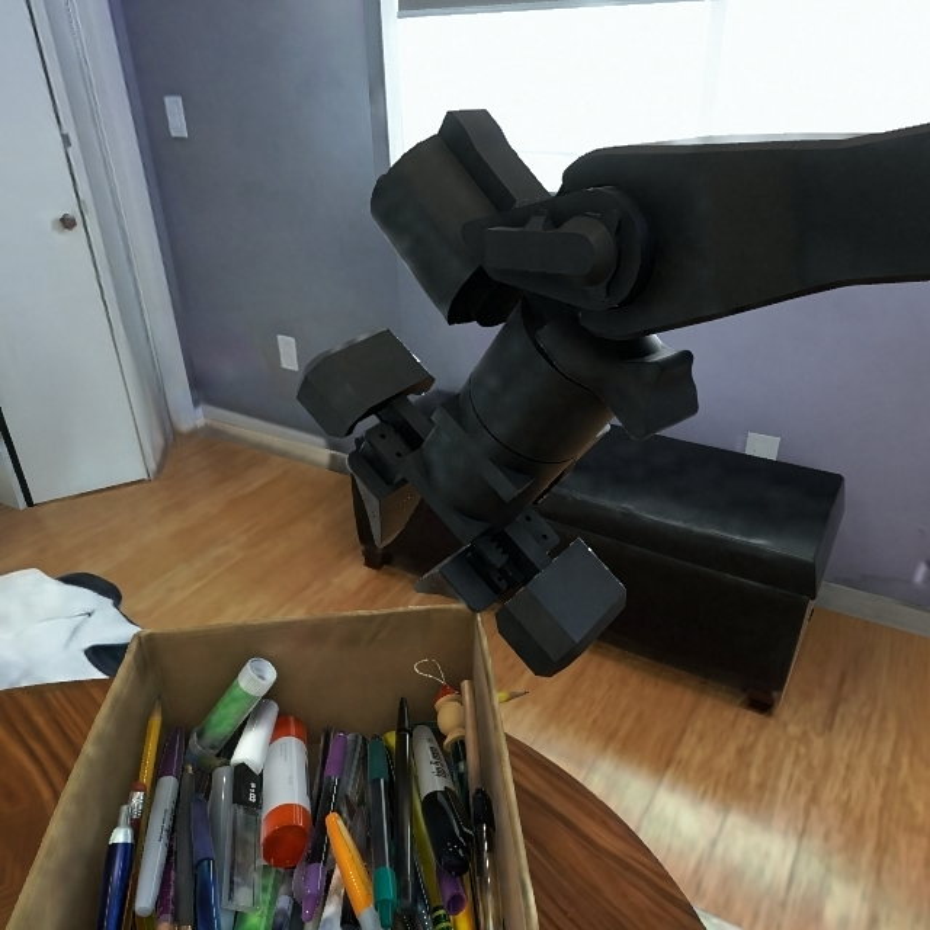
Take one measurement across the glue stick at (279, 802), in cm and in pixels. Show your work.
Physical size ~ 2.5 cm
Edge pixels: (263, 802), (309, 802)
Size in the image = 309 - 263 = 46 px
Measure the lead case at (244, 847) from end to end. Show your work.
Physical size ~ 5.5 cm
Edge pixels: (240, 911), (248, 806)
Size in the image = sqrt((248 - 240)**2 + (911 - 806)**2) = 105 px
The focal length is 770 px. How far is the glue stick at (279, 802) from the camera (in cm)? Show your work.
Depth = focal length * physical size / size in the image = 770 * 2.5 / 46 = 41.8 cm
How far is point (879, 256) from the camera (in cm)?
18.5
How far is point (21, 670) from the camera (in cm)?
114.3
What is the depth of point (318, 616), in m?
0.454
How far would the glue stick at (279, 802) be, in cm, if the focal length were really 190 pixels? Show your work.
Depth = focal length * physical size / size in the image = 190 * 2.5 / 46 = 10.3 cm
